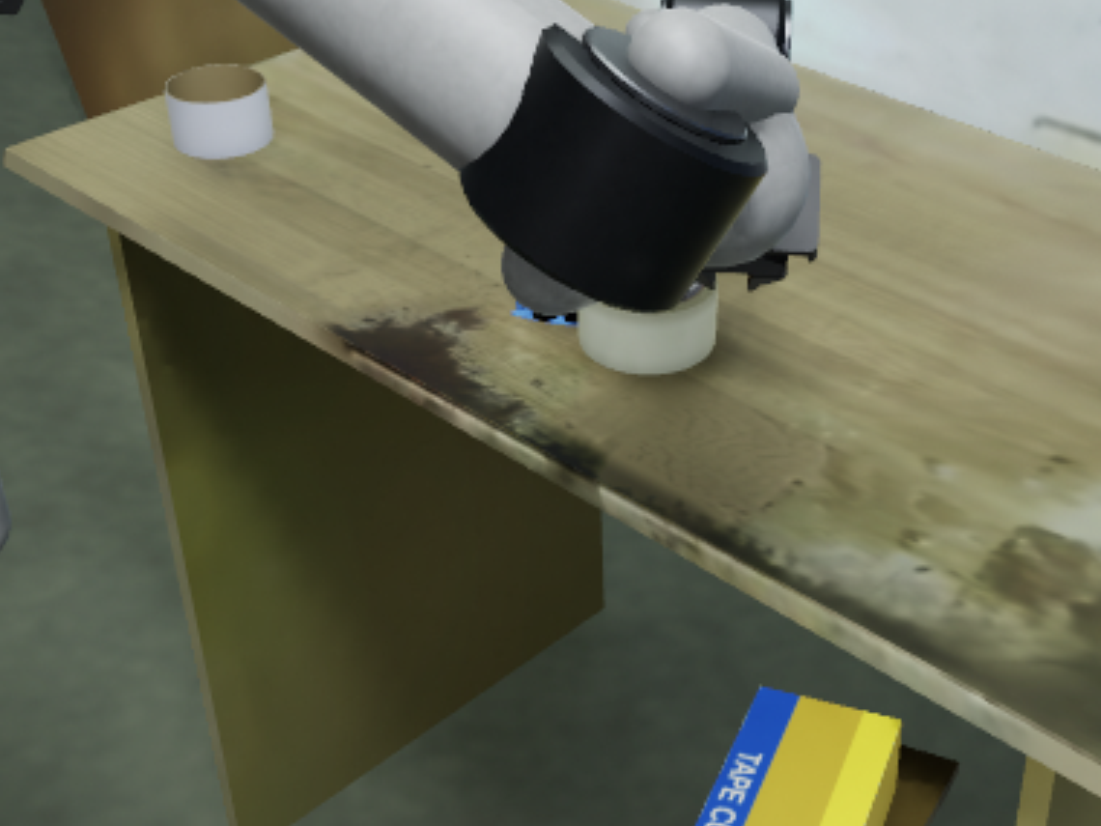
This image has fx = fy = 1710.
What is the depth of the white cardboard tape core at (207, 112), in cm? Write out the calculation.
Real size ≈ 7.7 cm
Opposite edges: (171, 119), (269, 102)
Apparent size = sqrt((269 - 171)^2 + (119 - 102)^2) = 99 px
Depth = focal length * real size / apparent size = 1710 * 7.7 / 99 = 133.0 cm
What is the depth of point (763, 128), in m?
0.62
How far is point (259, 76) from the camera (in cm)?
141.9
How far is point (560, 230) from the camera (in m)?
0.54
